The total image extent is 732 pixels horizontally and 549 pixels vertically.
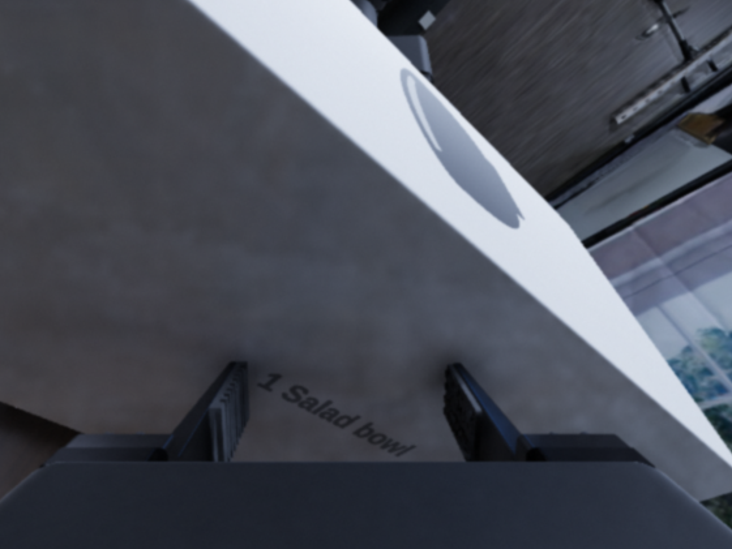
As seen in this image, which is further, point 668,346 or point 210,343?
point 668,346

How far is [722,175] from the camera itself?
0.93 m

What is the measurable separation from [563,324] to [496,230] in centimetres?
4.3

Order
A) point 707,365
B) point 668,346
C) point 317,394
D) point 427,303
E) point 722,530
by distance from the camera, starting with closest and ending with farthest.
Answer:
point 722,530, point 427,303, point 317,394, point 707,365, point 668,346

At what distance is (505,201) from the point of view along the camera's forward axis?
240 mm

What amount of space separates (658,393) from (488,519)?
17.0 cm

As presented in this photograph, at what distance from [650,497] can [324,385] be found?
0.12 meters

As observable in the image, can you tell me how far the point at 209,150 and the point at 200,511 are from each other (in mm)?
88

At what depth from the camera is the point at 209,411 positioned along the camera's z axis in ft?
0.44

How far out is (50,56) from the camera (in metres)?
0.10

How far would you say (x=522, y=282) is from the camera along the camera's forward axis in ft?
0.50

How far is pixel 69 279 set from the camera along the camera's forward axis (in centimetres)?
14.5

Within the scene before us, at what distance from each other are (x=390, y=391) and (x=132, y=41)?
151 mm

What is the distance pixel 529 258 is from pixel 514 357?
1.68 inches

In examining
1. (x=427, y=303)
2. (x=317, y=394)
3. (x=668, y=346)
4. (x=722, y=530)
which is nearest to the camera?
(x=722, y=530)

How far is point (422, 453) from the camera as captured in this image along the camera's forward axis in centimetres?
21.7

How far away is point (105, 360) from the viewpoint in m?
0.17

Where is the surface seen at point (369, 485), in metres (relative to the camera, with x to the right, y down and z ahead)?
(0.001, 0.042, 0.086)

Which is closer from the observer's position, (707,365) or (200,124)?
(200,124)

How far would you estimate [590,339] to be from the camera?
6.80 inches

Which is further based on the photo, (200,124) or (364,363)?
(364,363)

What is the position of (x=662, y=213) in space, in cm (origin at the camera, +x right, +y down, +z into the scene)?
(61.1, -12.7, 93.6)

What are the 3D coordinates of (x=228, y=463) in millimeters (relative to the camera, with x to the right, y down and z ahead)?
(-29, 41, 91)
